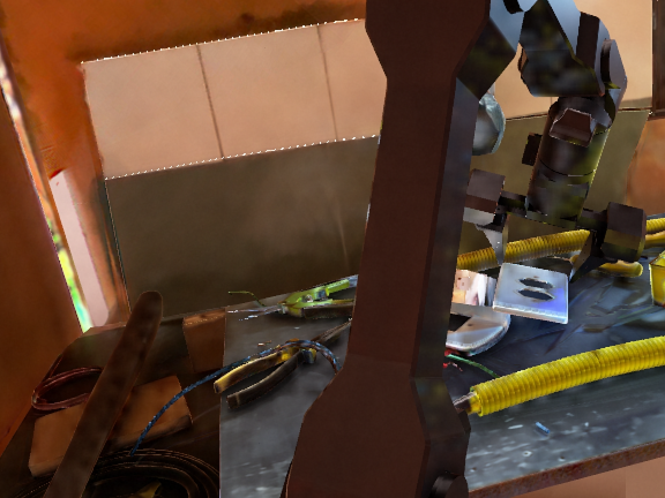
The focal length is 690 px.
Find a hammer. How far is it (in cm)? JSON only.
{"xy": [68, 478], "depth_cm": 60.9}
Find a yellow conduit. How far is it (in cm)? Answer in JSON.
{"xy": [591, 366], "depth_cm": 56.0}
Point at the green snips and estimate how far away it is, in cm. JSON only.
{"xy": [304, 299], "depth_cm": 77.1}
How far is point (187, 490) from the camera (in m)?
0.604
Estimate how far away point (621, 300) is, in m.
0.715
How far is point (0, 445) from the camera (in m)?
0.856
